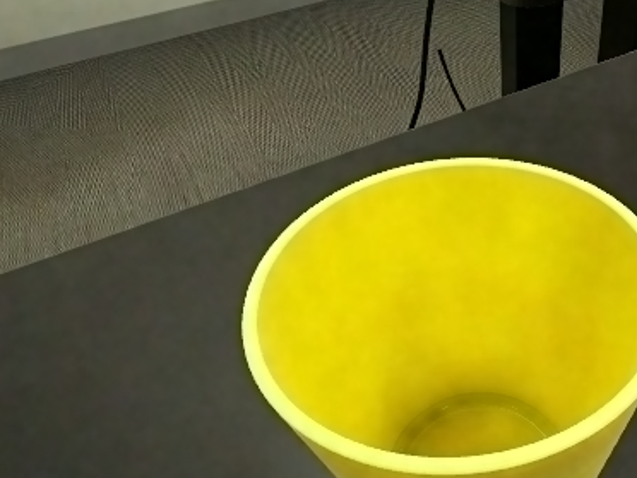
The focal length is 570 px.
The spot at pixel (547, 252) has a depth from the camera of 12.7 cm.
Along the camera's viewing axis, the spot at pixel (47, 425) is 21.4 cm out.
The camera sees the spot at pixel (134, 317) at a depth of 24.5 cm.
